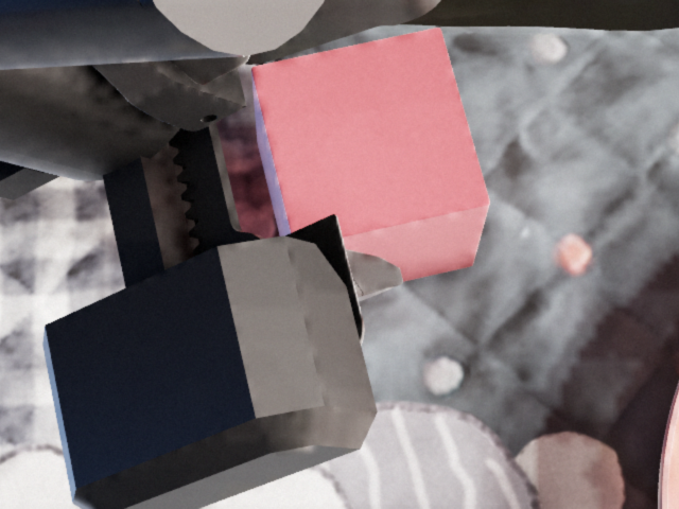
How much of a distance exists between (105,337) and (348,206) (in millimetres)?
111

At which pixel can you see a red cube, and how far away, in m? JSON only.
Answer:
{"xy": [342, 121], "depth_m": 0.439}

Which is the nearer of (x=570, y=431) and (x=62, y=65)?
(x=62, y=65)

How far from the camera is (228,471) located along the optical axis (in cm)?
32.3

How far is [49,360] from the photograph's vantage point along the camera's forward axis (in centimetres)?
34.5

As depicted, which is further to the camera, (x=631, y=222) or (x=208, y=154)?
(x=631, y=222)

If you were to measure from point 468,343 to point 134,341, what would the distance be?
0.525 feet

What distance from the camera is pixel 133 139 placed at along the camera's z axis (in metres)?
0.34

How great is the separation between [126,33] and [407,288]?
0.26 m

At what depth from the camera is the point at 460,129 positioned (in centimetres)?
43.9

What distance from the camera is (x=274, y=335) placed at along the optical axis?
0.32 m

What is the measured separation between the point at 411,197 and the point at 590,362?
7.6 cm

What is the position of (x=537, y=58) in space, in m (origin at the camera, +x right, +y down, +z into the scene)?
(0.056, -0.056, 0.500)

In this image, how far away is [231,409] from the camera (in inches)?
12.43

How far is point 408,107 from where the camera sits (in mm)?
440

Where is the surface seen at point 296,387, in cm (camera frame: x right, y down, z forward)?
(-0.8, 2.4, 31.6)

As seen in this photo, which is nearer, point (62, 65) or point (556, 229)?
point (62, 65)

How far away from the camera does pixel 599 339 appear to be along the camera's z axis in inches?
18.62
